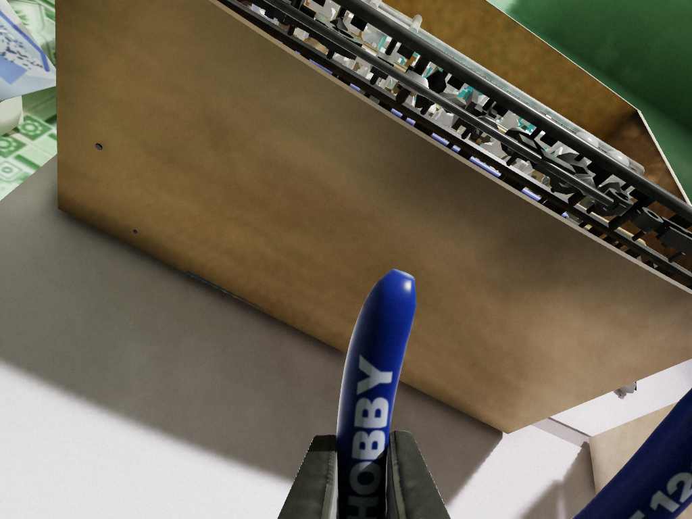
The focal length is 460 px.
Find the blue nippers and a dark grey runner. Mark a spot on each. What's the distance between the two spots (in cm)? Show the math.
Blue nippers: pixel (366, 435), depth: about 8.6 cm
Dark grey runner: pixel (566, 180), depth: about 15.9 cm
Offset across the image: about 9.4 cm
Depth offset = 15.9 - 8.6 = 7.3 cm
Straight-line distance = sqrt(offset across the image^2 + depth offset^2) = sqrt(9.4^2 + 7.3^2) = 11.9 cm
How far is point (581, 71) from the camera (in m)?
0.33
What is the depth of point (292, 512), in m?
0.07
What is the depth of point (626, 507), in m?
0.09
